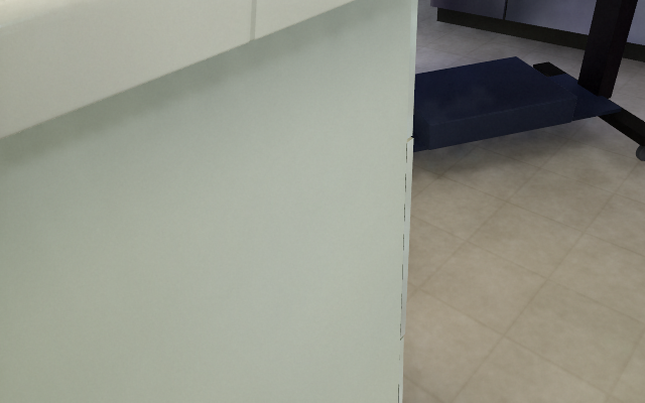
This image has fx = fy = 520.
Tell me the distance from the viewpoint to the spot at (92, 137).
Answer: 271 mm
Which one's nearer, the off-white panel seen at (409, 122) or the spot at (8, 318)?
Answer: the spot at (8, 318)
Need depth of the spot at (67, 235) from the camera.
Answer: 281 mm
